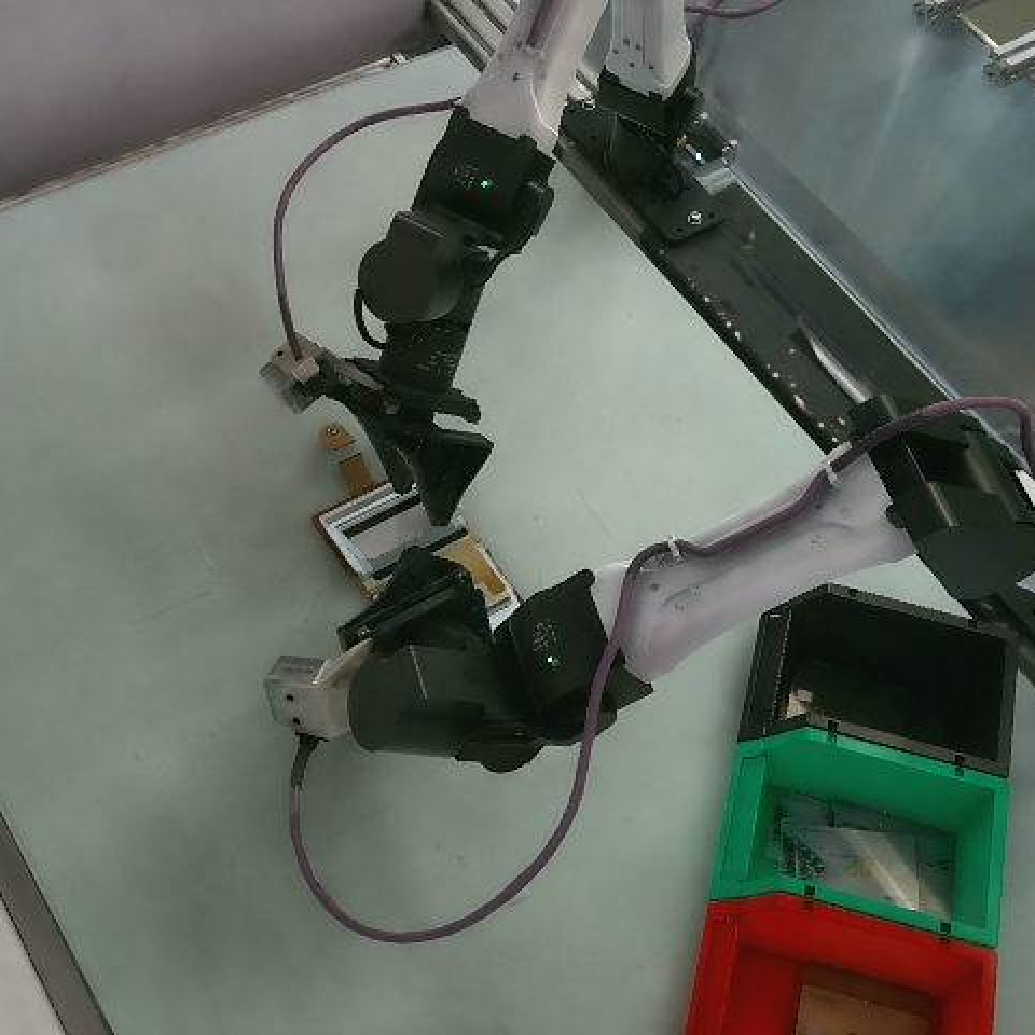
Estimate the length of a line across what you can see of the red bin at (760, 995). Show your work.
Actual size ≈ 19.0 cm
Opposite edges: (696, 963), (997, 963)
Size in the image = 997 − 696 = 301 px
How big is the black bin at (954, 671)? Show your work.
Actual size ≈ 18.6 cm
Opposite edges: (752, 658), (1015, 693)
Size in the image = √((1015 − 752)² + (693 − 658)²) = 265 px
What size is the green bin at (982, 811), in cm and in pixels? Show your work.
Actual size ≈ 18.6 cm
Opposite edges: (724, 807), (1004, 856)
Size in the image = √((1004 − 724)² + (856 − 807)²) = 284 px
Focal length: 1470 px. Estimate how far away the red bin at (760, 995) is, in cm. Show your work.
Depth = focal length × actual size / size in the image = 1470 × 19.0 / 301 = 92.8 cm
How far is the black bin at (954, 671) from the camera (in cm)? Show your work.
Depth = focal length × actual size / size in the image = 1470 × 18.6 / 265 = 103.2 cm
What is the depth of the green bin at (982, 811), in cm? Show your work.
Depth = focal length × actual size / size in the image = 1470 × 18.6 / 284 = 96.3 cm
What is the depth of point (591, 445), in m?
1.24
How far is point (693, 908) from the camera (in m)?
1.02
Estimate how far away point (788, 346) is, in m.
1.31
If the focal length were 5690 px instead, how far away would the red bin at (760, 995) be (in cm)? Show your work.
Depth = focal length × actual size / size in the image = 5690 × 19.0 / 301 = 359.2 cm
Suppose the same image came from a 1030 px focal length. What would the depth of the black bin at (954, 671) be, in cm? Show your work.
Depth = focal length × actual size / size in the image = 1030 × 18.6 / 265 = 72.3 cm
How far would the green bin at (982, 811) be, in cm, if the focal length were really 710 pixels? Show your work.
Depth = focal length × actual size / size in the image = 710 × 18.6 / 284 = 46.5 cm
